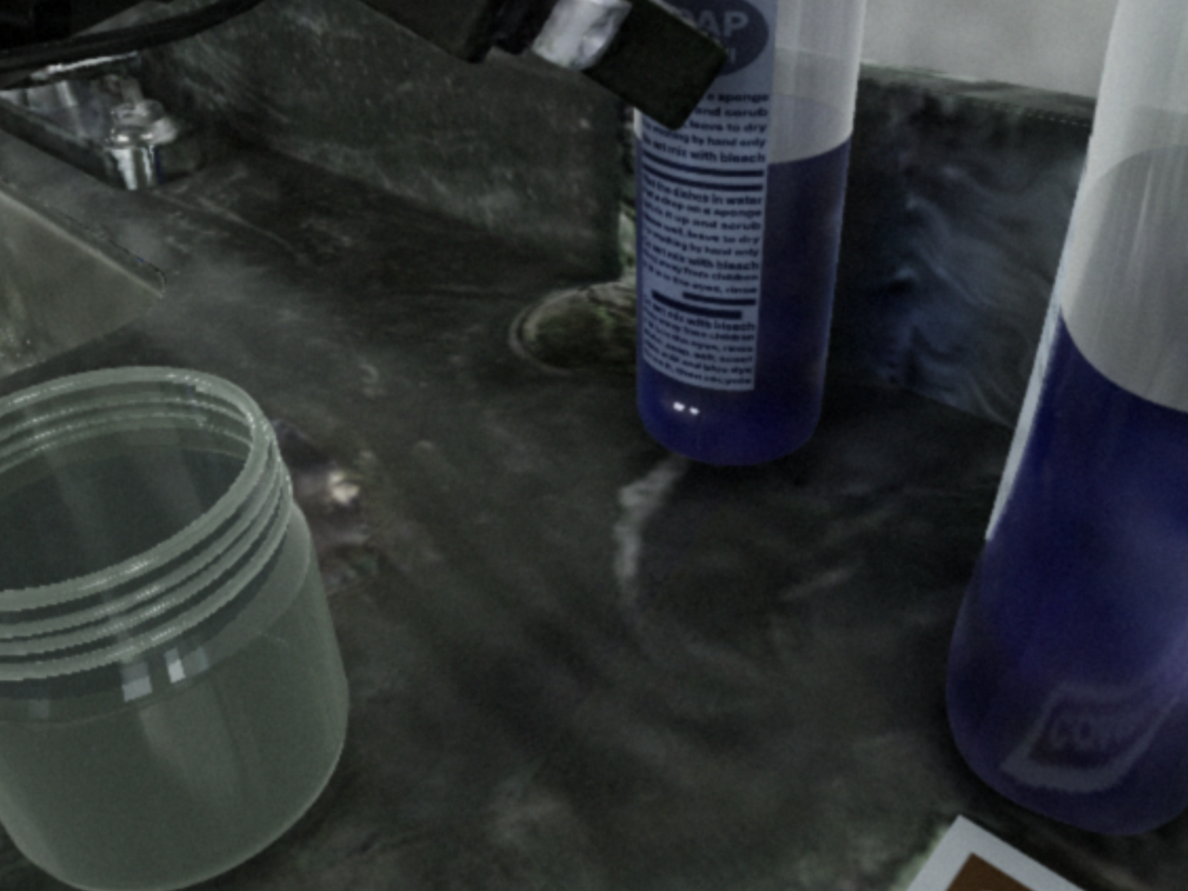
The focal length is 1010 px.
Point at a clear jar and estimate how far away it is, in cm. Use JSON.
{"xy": [100, 614], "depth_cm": 16.0}
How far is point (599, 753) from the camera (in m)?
0.228
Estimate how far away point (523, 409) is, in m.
0.343
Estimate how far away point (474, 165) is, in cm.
45.2
